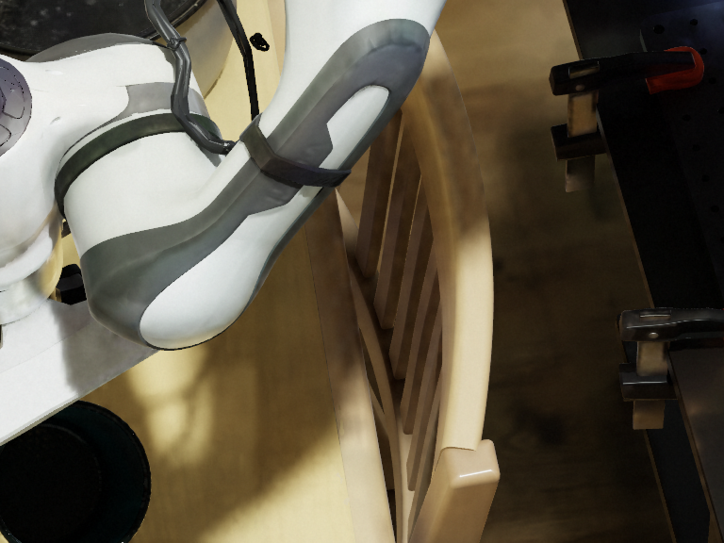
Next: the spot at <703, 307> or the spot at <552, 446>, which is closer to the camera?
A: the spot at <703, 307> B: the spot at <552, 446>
A
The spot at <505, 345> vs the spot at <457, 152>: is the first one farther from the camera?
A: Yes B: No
A
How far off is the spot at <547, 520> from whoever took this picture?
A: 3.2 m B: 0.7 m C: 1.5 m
A
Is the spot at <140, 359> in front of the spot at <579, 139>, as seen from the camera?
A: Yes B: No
A
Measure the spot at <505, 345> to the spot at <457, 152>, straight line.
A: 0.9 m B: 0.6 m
A
